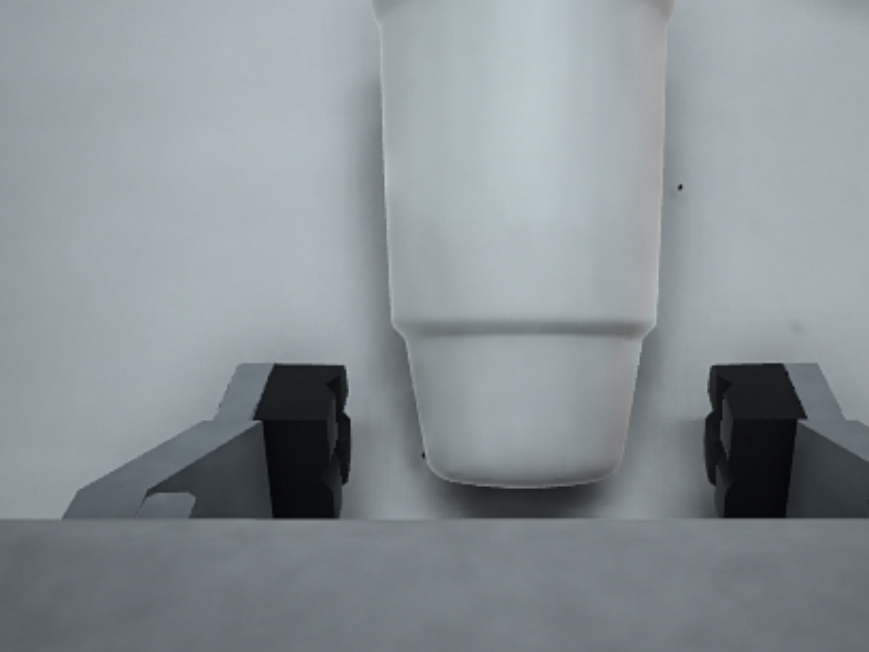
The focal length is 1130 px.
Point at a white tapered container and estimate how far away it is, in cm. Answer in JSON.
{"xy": [525, 272], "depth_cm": 14.8}
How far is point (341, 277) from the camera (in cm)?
18.4
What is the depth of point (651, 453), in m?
0.18
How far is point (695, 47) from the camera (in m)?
0.20
